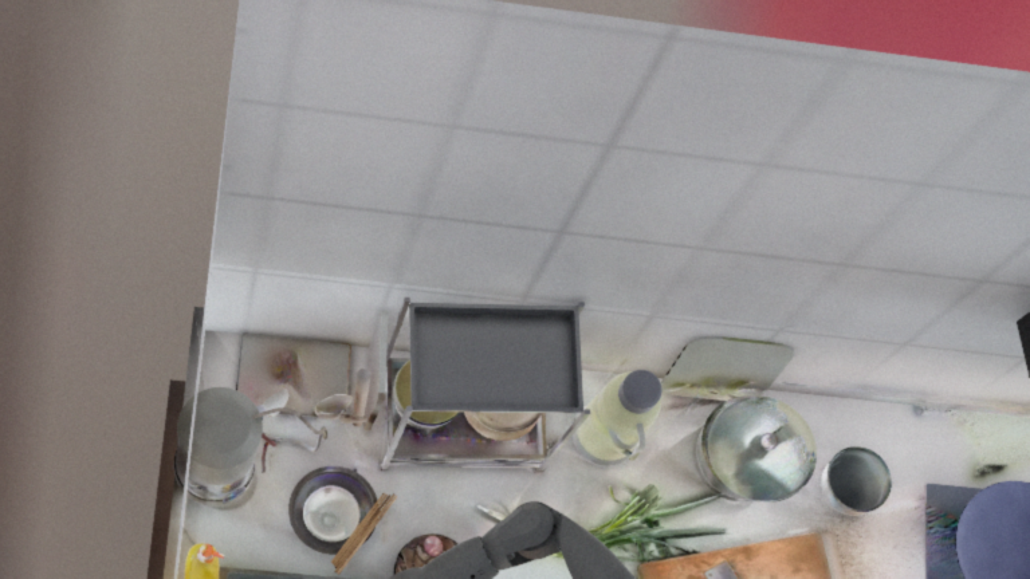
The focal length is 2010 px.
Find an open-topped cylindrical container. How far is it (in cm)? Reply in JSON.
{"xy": [853, 473], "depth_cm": 501.0}
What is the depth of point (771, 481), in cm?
483.9
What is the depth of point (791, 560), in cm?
489.1
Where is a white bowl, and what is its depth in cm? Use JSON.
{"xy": [338, 520], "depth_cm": 472.9}
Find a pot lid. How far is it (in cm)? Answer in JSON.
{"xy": [779, 445], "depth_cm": 486.7}
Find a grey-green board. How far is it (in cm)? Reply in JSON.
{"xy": [738, 357], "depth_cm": 475.7}
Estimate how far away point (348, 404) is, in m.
4.730
